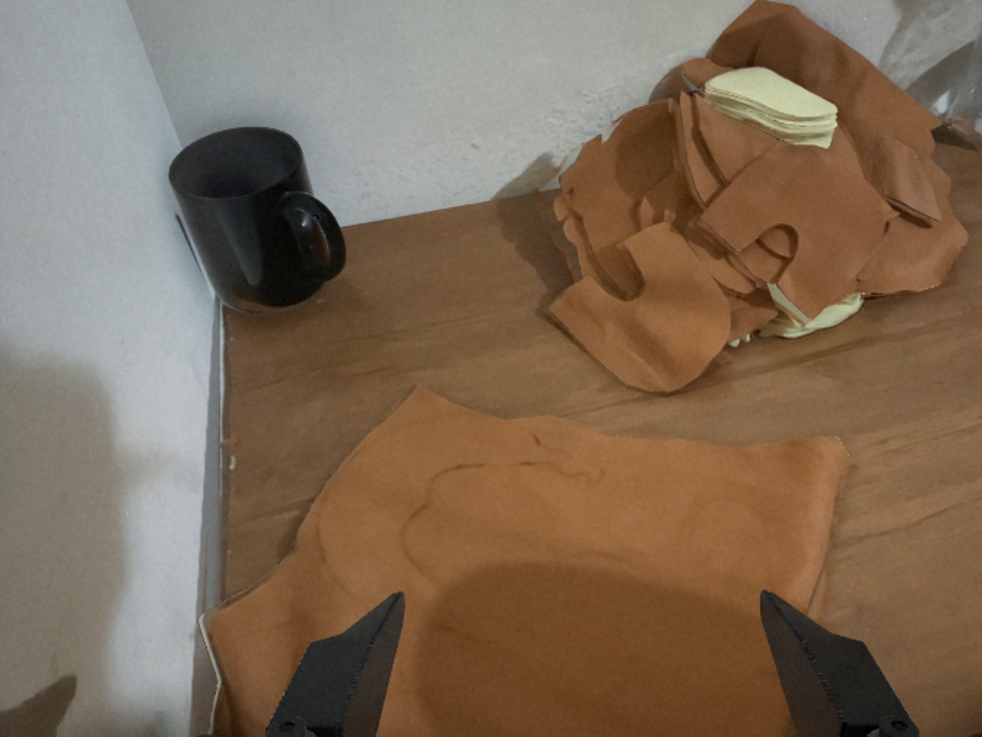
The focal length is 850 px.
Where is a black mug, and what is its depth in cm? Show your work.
Location: (260, 231)
Opposite edges: (224, 130), (295, 306)
Span in the image = sqrt((295 - 224)^2 + (306 - 130)^2) = 190 px
Real span ≈ 12.9 cm
Depth = focal length * real span / span in the image = 850 * 12.9 / 190 = 57.7 cm
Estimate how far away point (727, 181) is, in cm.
58.5
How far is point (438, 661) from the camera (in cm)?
41.9
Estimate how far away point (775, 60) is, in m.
0.678
